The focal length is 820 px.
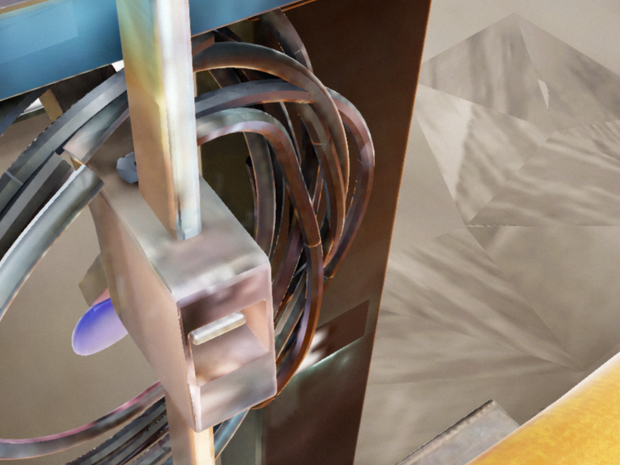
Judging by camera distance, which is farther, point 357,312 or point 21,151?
point 21,151

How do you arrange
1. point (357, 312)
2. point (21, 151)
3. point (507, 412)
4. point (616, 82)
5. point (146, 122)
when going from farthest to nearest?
point (616, 82), point (21, 151), point (507, 412), point (357, 312), point (146, 122)

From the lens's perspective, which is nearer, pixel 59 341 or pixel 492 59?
pixel 59 341

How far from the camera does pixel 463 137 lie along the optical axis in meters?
1.304

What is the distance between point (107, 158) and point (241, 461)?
0.367 metres

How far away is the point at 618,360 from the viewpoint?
53.1 centimetres

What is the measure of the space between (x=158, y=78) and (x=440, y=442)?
76.9 centimetres

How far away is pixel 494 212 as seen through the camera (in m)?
1.188

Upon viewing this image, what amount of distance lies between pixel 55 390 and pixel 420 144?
65.9cm

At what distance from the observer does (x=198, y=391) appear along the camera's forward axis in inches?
6.57

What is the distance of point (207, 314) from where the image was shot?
155 mm

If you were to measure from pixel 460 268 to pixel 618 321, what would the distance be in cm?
21.3

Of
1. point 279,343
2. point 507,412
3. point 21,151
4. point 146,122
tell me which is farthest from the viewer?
point 21,151

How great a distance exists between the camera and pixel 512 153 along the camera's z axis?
1281mm

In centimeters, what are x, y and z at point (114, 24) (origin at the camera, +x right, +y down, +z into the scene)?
(-3.4, -3.6, 14.4)

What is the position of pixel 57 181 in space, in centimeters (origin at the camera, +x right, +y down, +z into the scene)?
(-5.0, -1.0, 16.2)

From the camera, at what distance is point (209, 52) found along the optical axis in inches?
7.13

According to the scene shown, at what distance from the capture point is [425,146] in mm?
1284

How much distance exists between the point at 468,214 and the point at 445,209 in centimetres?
3.5

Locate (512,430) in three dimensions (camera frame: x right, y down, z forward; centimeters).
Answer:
(21.3, 20.9, 86.0)

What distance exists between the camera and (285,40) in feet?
0.690

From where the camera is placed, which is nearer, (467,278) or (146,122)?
(146,122)

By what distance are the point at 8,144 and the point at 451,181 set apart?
67.1cm
